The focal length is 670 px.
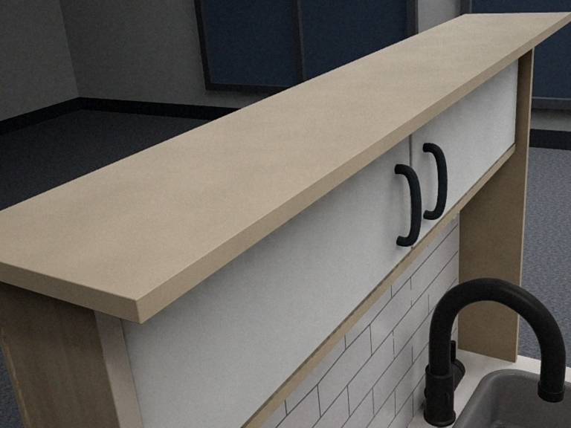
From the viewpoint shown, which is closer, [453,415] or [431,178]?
[431,178]

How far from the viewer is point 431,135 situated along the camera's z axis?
0.53m

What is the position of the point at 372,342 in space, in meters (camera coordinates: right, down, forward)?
(0.085, 0.125, 0.650)

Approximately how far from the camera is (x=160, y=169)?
324 millimetres

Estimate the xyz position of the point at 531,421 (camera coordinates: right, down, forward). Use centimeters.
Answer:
(30.4, 25.7, 83.3)

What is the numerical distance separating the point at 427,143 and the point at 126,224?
1.024 ft

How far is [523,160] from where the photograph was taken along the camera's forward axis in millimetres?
758

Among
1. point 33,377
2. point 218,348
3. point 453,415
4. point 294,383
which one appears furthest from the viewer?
point 453,415

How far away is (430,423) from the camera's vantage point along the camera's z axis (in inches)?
30.24

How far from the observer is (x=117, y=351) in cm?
25.3

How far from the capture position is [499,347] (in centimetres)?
86.5

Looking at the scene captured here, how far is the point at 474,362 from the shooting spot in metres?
0.87

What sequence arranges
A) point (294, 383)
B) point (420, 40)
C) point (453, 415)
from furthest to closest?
1. point (453, 415)
2. point (420, 40)
3. point (294, 383)

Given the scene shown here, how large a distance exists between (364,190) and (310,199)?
158mm

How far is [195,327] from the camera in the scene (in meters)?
0.31

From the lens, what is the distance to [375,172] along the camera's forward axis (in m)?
0.45

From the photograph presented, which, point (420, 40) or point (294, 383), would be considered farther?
point (420, 40)

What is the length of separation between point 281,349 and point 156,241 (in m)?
0.15

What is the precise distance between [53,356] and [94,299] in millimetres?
72

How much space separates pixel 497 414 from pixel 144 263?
0.74m

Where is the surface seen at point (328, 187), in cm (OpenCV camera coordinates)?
(1.9, -1.2, 30.0)

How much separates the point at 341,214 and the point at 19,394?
20.8cm

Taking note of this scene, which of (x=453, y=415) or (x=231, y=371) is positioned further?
(x=453, y=415)
